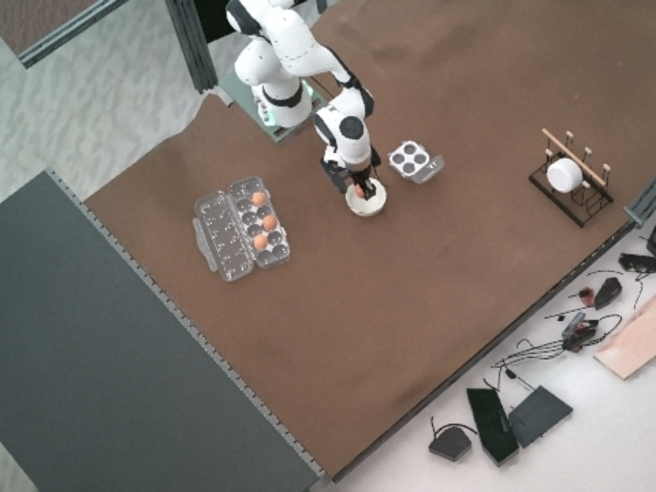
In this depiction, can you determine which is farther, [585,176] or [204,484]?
[585,176]

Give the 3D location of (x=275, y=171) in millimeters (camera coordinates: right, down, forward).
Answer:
(-160, -227, 4586)

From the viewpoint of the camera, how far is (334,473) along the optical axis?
4151 mm

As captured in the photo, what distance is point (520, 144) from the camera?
4541mm

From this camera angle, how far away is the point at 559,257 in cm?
436.5

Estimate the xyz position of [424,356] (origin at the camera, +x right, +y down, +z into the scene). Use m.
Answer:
(0.274, 0.313, 4.274)

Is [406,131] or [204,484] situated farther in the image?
[406,131]

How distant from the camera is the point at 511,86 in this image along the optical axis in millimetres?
4632

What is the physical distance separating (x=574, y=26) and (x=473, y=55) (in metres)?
0.33

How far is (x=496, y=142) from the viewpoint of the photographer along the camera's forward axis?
455.1 cm

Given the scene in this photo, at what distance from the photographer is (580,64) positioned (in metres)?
4.64

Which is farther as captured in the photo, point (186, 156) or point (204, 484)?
point (186, 156)

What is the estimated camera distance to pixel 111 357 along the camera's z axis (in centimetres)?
437.3

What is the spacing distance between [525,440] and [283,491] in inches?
27.33

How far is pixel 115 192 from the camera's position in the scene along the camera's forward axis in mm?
4612

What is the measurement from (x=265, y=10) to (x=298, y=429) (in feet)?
3.82

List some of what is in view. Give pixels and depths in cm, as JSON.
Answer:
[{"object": "dark flat slab", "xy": [533, 417], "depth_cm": 425.5}]

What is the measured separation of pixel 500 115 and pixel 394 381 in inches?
36.19
